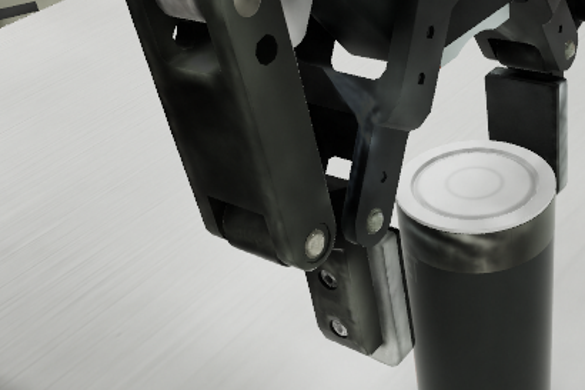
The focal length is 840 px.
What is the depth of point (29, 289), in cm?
34.2
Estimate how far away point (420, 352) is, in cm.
23.3
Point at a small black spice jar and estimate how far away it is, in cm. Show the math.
Pixel: (474, 379)
Edge pixels: (414, 357), (551, 350)
Apparent span = sqrt((551 - 414)**2 + (357 - 350)**2) = 137 px
Actual span ~ 3.8 cm
Distance from the camera = focal length * actual span / apparent span = 840 * 3.8 / 137 = 23.3 cm
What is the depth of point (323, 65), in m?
0.180
